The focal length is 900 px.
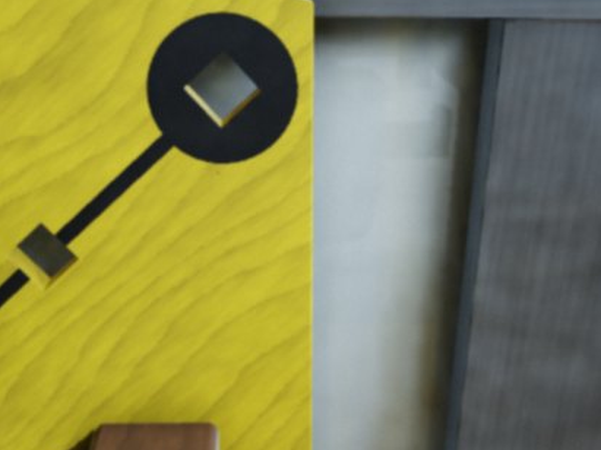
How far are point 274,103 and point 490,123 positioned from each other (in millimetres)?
38

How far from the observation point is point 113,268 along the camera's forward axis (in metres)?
0.137

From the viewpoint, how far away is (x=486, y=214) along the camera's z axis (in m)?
0.152

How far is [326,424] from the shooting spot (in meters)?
0.177

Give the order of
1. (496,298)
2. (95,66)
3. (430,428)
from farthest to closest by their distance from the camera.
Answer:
(430,428) > (496,298) > (95,66)

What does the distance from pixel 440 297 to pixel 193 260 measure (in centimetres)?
5.3

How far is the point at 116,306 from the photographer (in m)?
0.139

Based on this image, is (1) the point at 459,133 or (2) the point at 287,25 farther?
(1) the point at 459,133

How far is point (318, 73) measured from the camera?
6.05 inches

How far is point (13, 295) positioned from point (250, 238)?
0.038 metres

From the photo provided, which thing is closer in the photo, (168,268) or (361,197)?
(168,268)

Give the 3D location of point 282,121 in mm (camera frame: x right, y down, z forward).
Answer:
(-3, -15, 132)

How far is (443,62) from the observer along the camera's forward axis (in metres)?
0.154

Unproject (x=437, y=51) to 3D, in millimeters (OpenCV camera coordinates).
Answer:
(23, -29, 154)

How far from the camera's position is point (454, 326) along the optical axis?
6.74 inches

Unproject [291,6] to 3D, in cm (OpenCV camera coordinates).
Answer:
(-0.1, -3.1, 12.8)

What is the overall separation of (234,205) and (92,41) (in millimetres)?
31

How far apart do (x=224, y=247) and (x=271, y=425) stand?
0.104 feet

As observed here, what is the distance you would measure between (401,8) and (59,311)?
70mm

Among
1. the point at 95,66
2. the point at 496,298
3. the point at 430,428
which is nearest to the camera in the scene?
the point at 95,66

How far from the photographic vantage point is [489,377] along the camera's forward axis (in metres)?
0.162

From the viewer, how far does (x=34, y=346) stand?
14.0 centimetres

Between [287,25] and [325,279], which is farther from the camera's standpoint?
[325,279]
